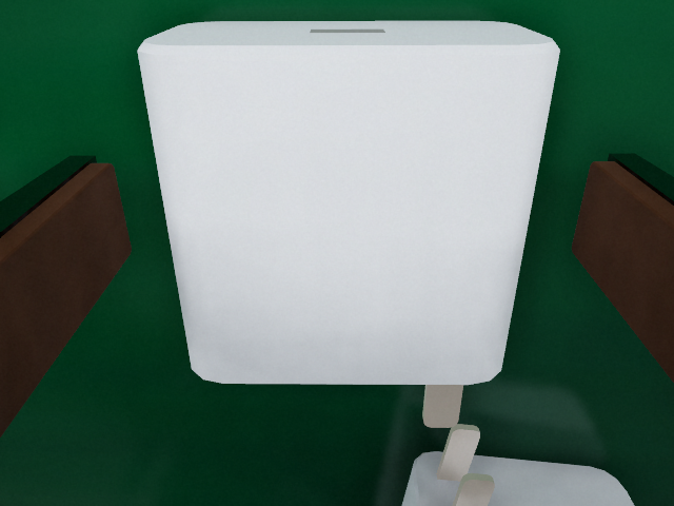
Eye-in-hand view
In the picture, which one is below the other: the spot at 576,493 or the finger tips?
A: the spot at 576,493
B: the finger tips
A: the spot at 576,493
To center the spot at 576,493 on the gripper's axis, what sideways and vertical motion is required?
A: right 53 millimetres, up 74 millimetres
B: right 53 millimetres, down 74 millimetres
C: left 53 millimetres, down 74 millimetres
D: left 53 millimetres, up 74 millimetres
B: right 53 millimetres, down 74 millimetres
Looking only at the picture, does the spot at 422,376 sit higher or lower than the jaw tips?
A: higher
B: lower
B: lower
